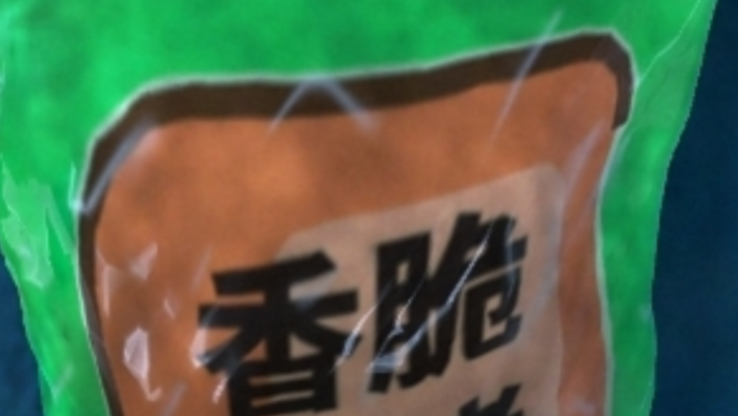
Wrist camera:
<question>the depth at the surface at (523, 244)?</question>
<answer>15.9 centimeters</answer>
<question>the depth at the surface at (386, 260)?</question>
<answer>15.6 centimeters</answer>
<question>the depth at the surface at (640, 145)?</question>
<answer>17.1 centimeters</answer>
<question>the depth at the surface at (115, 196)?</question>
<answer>15.8 centimeters</answer>
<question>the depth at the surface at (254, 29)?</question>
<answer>16.1 centimeters</answer>
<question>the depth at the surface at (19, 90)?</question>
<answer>16.4 centimeters</answer>
